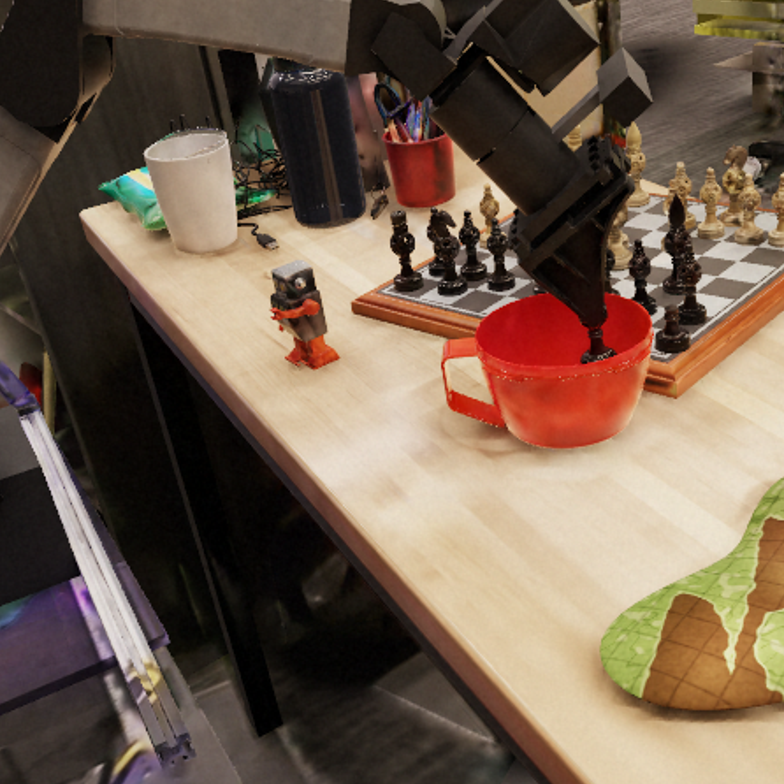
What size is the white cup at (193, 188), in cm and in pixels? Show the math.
Actual size ≈ 15.3 cm
Edges: (182, 130), (206, 252)
Apparent size = √((206 - 182)² + (252 - 130)²) = 124 px
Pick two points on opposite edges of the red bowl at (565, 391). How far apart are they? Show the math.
Actual size ≈ 16.3 cm
Edges: (441, 370), (646, 370)
Apparent size = 646 - 441 = 205 px
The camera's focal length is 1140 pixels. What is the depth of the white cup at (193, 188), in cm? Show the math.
Distance = focal length · actual size / apparent size = 1140 · 15.3 / 124 = 140.7 cm
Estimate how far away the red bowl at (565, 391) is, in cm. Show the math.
Distance = focal length · actual size / apparent size = 1140 · 16.3 / 205 = 90.6 cm
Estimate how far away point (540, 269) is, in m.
0.862
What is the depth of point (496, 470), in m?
0.875
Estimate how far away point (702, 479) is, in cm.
83.0
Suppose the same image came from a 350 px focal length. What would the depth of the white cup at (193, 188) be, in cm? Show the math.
Distance = focal length · actual size / apparent size = 350 · 15.3 / 124 = 43.2 cm
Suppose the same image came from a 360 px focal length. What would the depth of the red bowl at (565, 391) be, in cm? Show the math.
Distance = focal length · actual size / apparent size = 360 · 16.3 / 205 = 28.6 cm
